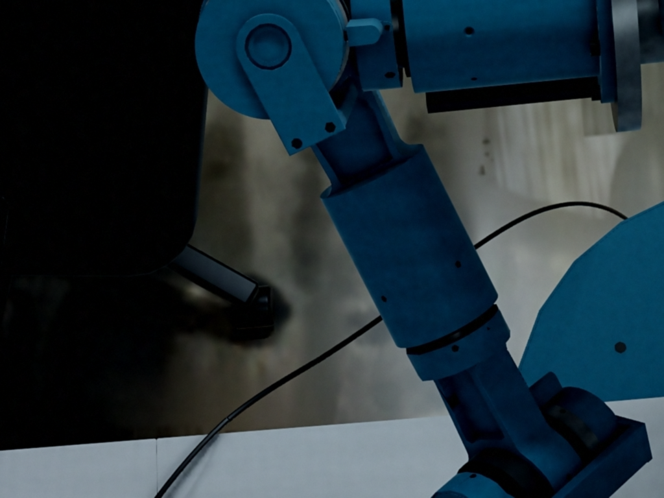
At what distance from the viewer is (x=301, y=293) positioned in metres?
2.597

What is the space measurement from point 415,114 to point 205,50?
56.31 inches

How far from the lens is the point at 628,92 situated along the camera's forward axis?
125.3 cm

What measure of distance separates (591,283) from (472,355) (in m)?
0.862

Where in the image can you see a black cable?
(288, 378)

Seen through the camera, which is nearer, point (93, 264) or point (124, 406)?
point (93, 264)

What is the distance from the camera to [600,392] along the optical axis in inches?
86.76

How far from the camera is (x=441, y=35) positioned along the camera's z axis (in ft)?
4.186

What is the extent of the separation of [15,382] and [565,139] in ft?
2.559

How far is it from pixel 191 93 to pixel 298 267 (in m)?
0.462

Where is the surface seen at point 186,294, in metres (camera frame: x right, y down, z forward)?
(-0.189, 0.059, 2.618)

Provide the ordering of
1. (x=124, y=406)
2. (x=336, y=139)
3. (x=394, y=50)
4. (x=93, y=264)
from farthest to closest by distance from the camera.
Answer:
1. (x=124, y=406)
2. (x=93, y=264)
3. (x=336, y=139)
4. (x=394, y=50)

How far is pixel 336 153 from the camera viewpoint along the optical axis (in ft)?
4.624

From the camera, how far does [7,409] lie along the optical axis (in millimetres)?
2589

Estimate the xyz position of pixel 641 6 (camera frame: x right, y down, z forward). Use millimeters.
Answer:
(194, -152, 1266)

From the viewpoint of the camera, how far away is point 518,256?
2.578 meters

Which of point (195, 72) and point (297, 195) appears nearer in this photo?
point (195, 72)

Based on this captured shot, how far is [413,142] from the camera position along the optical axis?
8.720 ft
